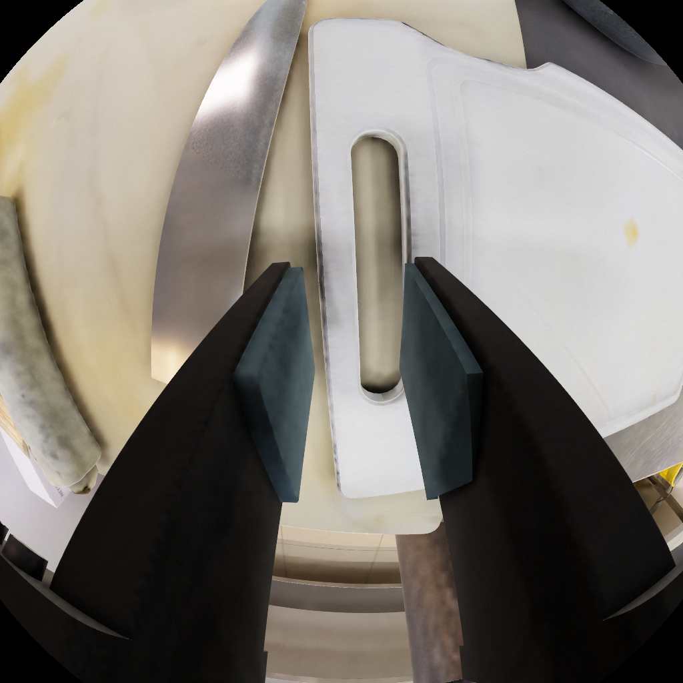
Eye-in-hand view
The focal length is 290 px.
Prompt: Verify: TCP axis passes within 0.03 m of the spot at column 401, row 251. Yes or no?
Response: Yes.

Prompt: The spot at column 303, row 249 left of the gripper? Yes or no?
Response: Yes.

Prompt: fingers to the spot at column 38, row 279 how far
Response: 0.185 m.

Prompt: fingertips to the spot at column 303, row 249, forward component along the tool axis only?
Response: 0.042 m.

